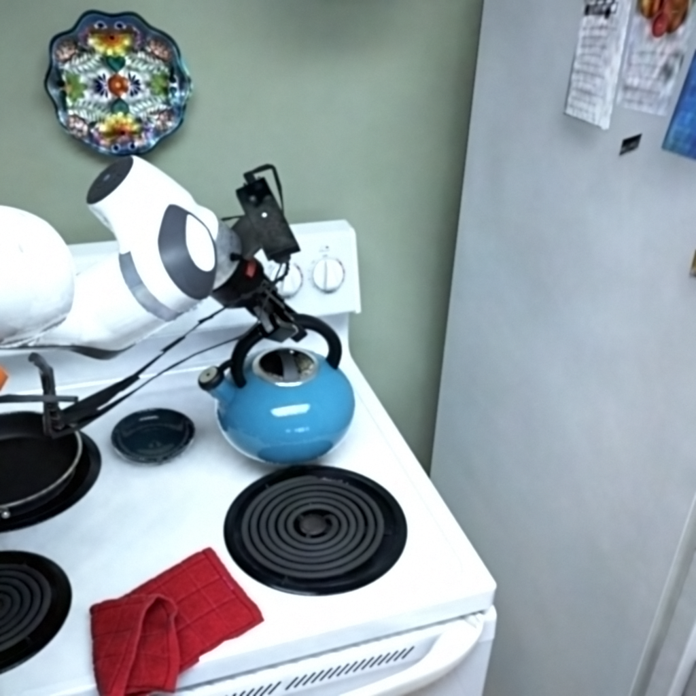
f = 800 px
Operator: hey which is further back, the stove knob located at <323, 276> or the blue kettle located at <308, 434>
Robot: The stove knob
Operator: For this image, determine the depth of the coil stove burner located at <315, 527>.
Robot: Approx. 42.0 inches
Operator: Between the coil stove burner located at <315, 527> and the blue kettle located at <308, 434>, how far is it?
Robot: Approx. 4.9 inches
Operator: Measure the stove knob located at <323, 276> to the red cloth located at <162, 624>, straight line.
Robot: Approx. 24.6 inches
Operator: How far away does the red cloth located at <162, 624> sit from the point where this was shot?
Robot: Approx. 35.8 inches
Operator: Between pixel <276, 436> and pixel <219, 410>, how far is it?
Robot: Approx. 3.9 inches
